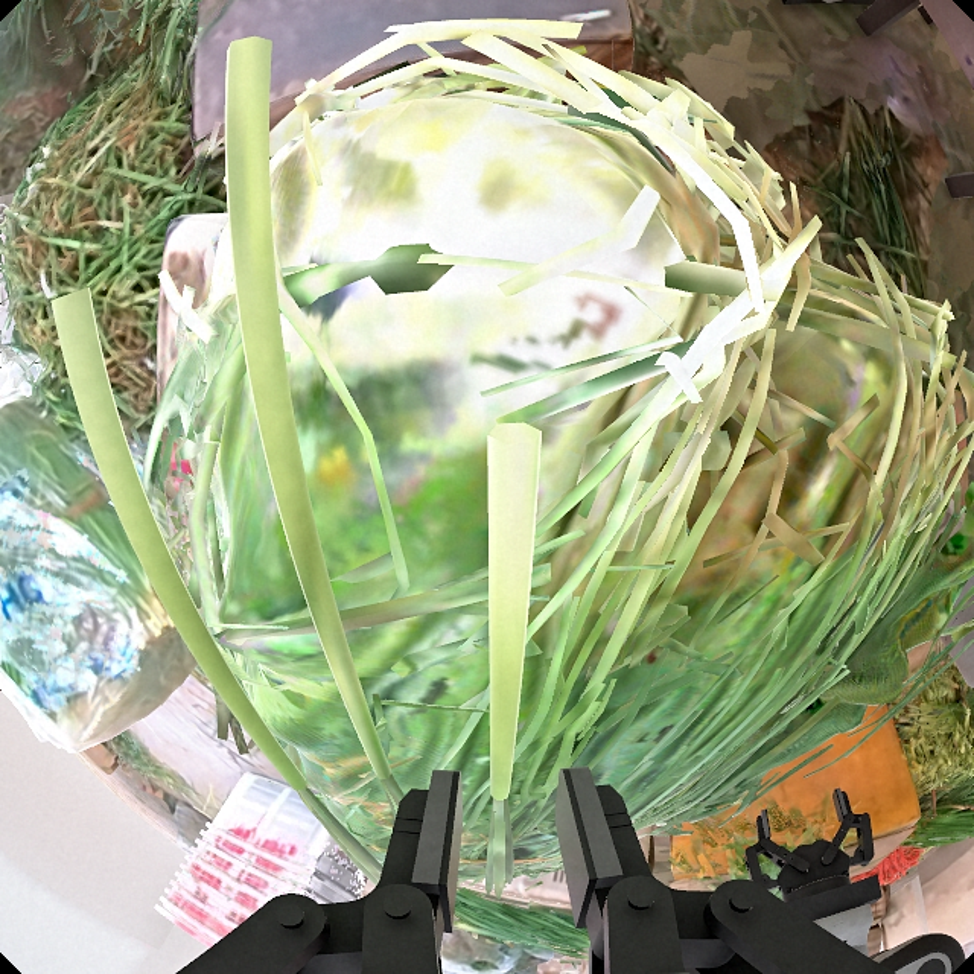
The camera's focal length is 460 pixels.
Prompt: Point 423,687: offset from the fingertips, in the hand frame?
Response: Should be 22 mm left, 26 mm up and 19 mm forward.

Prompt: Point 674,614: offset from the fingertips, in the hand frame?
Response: Should be 40 mm right, 47 mm up and 16 mm forward.

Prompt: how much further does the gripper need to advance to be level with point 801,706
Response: Around 38 mm to go.

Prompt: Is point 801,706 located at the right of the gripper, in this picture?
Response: Yes

